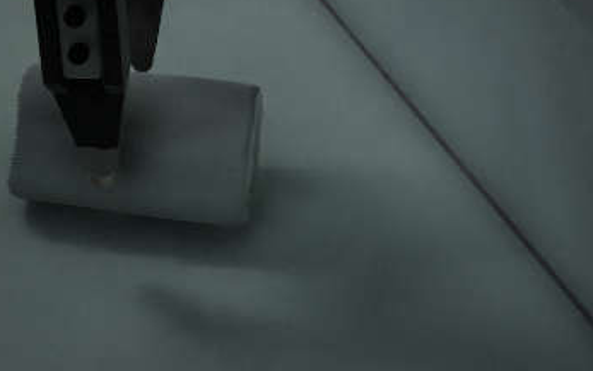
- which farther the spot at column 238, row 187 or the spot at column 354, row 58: spot at column 354, row 58
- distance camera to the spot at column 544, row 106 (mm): 604
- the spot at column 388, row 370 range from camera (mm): 568
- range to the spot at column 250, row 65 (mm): 699
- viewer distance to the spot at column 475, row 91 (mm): 642
